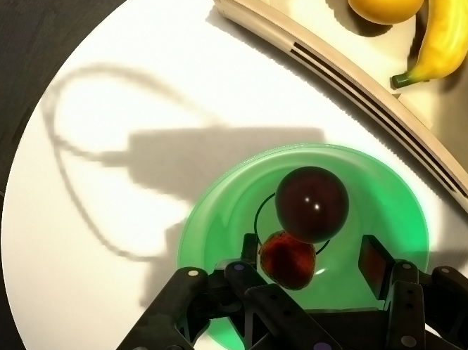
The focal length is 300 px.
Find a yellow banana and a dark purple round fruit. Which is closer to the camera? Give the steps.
Yellow banana: pixel (443, 53), depth ~ 15.0 cm
Dark purple round fruit: pixel (314, 200), depth ~ 17.3 cm
Compare the depths: 15.0 < 17.3
Closer to the camera: yellow banana
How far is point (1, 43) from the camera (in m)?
0.833
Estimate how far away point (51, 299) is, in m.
0.292
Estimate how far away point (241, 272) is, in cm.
11.7
